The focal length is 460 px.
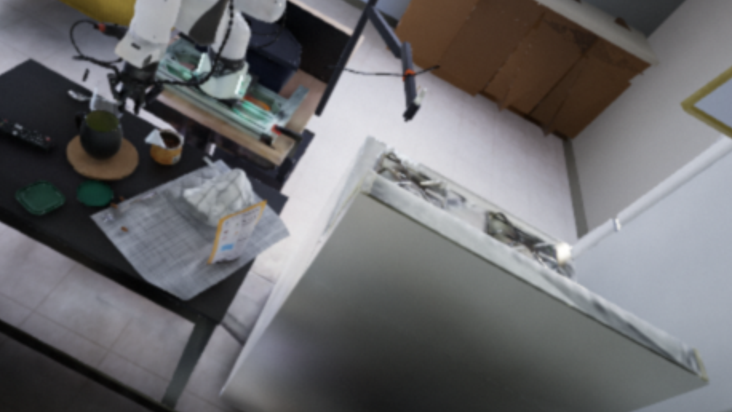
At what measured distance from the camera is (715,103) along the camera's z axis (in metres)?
0.555

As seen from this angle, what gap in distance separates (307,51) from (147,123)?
786 mm

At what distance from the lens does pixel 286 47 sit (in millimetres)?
1734

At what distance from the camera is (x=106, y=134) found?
106.9cm

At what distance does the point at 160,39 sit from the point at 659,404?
4.420 ft

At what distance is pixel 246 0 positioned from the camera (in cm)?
128.9

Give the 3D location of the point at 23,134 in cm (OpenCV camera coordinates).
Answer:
(-89.8, -18.9, 104.8)

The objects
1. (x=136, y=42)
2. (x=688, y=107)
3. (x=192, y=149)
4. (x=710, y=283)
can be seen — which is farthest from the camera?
(x=192, y=149)

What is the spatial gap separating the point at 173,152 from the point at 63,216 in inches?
13.66

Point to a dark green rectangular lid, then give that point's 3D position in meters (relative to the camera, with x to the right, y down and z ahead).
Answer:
(32, 200), at (-0.811, -0.018, 0.967)

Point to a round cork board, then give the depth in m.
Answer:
(80,162), 1.097 m

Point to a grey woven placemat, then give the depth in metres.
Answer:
(179,257), 1.068 metres

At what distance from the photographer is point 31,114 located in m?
1.129

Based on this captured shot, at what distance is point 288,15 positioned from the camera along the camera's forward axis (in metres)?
1.772

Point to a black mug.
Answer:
(106, 134)

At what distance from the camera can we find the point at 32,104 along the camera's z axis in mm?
1152

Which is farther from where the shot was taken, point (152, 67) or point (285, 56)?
point (285, 56)

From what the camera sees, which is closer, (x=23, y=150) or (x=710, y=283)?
(x=23, y=150)

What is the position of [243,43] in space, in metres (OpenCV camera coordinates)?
(-0.403, -0.501, 1.402)

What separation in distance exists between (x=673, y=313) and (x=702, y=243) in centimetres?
19.2

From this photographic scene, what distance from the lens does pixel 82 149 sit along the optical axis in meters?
1.125
